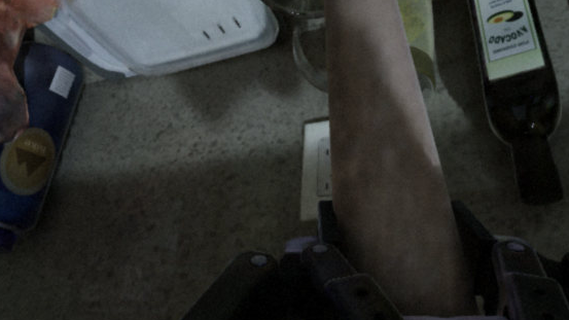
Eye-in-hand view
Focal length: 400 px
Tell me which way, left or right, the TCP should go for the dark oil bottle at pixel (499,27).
Right.
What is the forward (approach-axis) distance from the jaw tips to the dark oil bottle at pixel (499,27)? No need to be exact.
About 0.22 meters along the axis.
